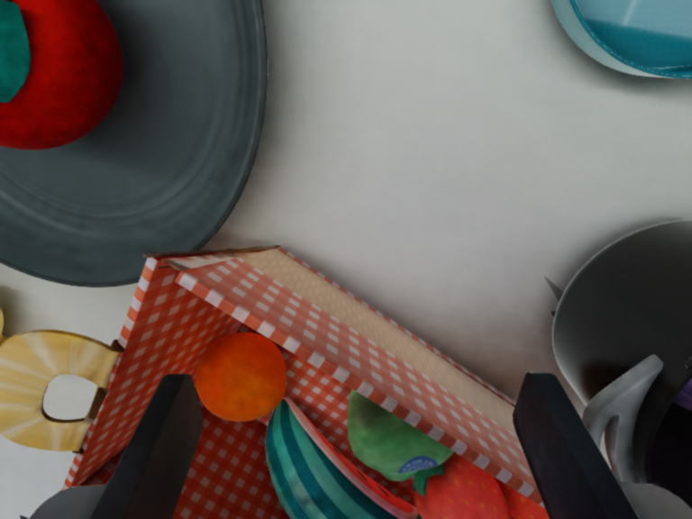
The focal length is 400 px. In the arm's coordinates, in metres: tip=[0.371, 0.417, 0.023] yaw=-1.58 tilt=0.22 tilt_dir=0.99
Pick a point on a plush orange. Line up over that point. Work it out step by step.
Plush orange: pixel (234, 360)
Where the gripper would land: (390, 229)
Gap right in the picture: about -0.083 m
Gap up in the picture: about -0.072 m
Picture right, in the arm's axes = (cos(yaw), sin(yaw)) = (cos(-1.58), sin(-1.58)) = (-0.009, -1.000)
Picture up, in the arm's axes = (-sin(yaw), cos(yaw)) = (1.000, -0.009)
Move = gap right * picture right + gap up * picture up = -0.083 * (-0.009, -1.000) + (-0.072) * (1.000, -0.009) = (-0.071, 0.084) m
Goal = tip + move = (0.371, 0.417) + (-0.071, 0.084) = (0.300, 0.501) m
Distance to move = sqrt((-0.071)^2 + 0.084^2) = 0.110 m
Lined up before the move (within 0.02 m)? 0.110 >= 0.02, so no
